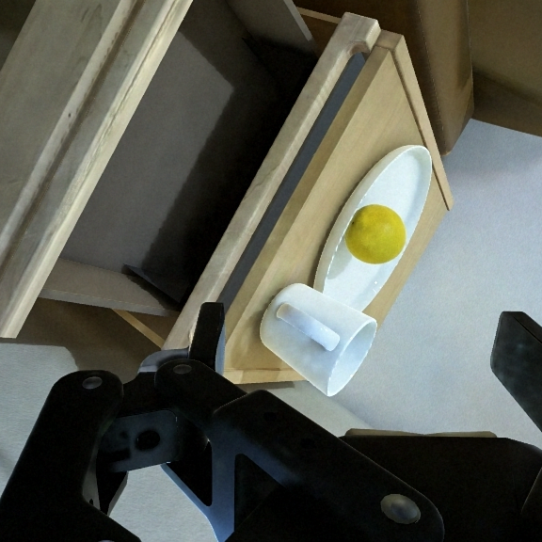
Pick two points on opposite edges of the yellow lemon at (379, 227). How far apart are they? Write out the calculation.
Physical size ≈ 6.6 cm
Opposite edges: (363, 261), (390, 208)
Size in pixels = √((390 - 363)² + (261 - 208)²) = 59 px
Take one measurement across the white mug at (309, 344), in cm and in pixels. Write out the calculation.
Physical size ≈ 8.3 cm
Opposite edges: (296, 371), (333, 298)
Size in pixels = √((333 - 296)² + (371 - 298)²) = 82 px
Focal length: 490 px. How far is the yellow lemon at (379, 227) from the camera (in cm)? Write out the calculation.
Depth = focal length × physical size / size in pixels = 490 × 6.6 / 59 = 54.8 cm
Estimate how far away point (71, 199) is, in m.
0.343
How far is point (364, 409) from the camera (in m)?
1.149
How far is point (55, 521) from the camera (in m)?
0.071
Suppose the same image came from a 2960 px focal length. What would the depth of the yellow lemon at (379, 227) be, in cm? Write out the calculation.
Depth = focal length × physical size / size in pixels = 2960 × 6.6 / 59 = 331.1 cm
